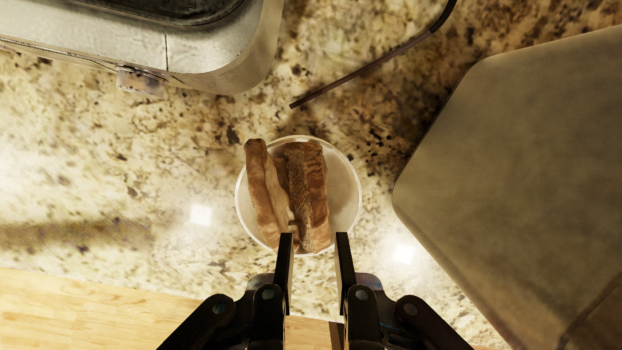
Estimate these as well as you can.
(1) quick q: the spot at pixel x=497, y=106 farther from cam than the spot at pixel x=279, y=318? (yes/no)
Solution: Yes
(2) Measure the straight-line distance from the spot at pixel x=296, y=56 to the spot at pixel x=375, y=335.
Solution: 0.223m
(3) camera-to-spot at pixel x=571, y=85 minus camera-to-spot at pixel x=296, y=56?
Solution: -0.104m
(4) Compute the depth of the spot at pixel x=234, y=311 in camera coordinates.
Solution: 0.098m
